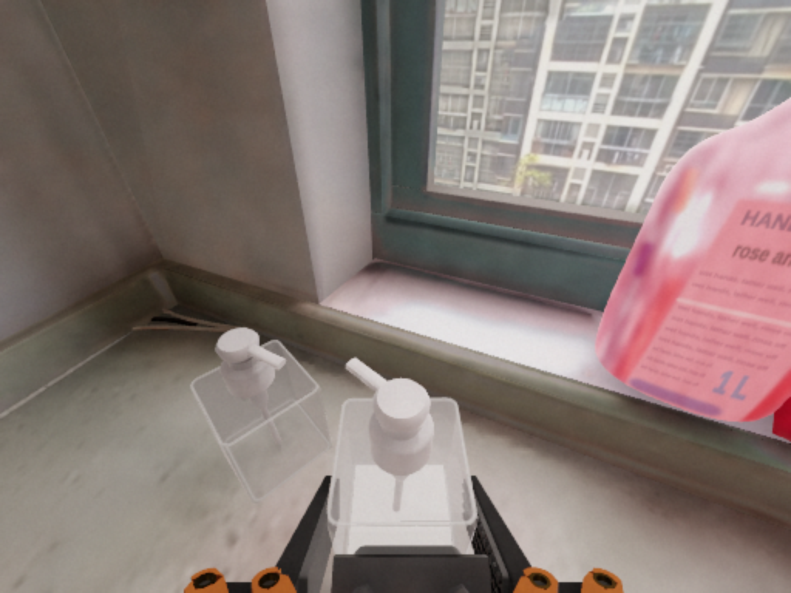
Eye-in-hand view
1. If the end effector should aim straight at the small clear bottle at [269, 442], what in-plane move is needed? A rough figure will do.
Left by 8 centimeters / up by 1 centimeter
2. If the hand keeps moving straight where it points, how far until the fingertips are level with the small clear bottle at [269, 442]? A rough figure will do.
3 centimeters
